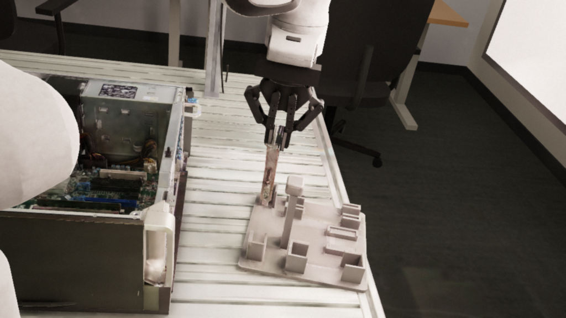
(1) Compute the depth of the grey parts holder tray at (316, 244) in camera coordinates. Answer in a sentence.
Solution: The depth is 89.3 centimeters.
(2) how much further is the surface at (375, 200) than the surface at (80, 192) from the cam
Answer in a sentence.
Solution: The gap is 157.1 centimeters.
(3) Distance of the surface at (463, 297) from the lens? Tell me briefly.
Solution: 200.3 centimeters from the camera.
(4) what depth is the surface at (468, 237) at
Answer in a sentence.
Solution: It's about 233.0 centimeters away.
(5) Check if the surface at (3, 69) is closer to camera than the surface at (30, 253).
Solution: yes
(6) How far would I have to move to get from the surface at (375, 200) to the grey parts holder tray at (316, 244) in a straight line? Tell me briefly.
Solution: Approximately 162.1 centimeters.
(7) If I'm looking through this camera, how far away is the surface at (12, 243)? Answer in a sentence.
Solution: I'd say 63.1 centimeters.
